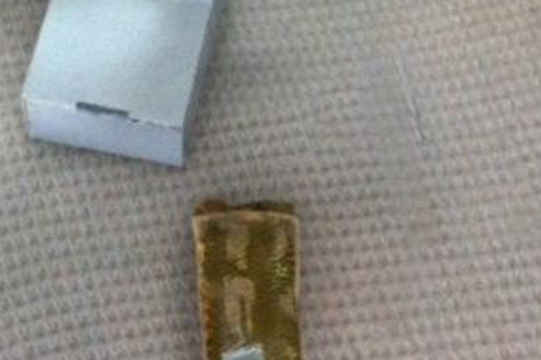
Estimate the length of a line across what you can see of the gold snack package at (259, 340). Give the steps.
Actual size ≈ 4.8 cm
Endpoints: (203, 343), (299, 338)
Size in pixels = √((299 - 203)² + (343 - 338)²) = 96 px
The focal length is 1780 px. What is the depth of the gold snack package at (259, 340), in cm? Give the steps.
Distance from the camera = focal length × actual size / size in pixels = 1780 × 4.8 / 96 = 89.0 cm
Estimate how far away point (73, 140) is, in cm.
100.4
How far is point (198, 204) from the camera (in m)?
0.985
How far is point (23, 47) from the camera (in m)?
1.046
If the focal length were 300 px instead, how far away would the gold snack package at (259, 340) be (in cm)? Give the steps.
Distance from the camera = focal length × actual size / size in pixels = 300 × 4.8 / 96 = 15.0 cm
